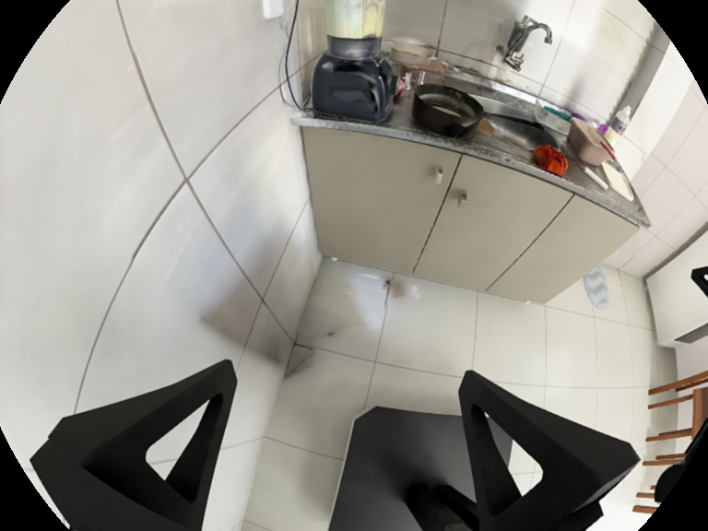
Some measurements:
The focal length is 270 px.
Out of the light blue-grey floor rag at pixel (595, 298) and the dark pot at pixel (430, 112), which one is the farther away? I think the light blue-grey floor rag.
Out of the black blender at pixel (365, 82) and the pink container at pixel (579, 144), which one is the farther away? I think the pink container.
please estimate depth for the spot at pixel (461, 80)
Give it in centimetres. It's roughly 79.3 cm from the lens.
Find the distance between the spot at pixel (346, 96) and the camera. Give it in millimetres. It's about 545 mm away.
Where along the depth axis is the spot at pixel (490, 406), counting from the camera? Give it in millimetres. It's roughly 76 mm from the lens.
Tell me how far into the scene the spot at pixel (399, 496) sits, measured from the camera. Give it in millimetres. Depth: 646 mm.
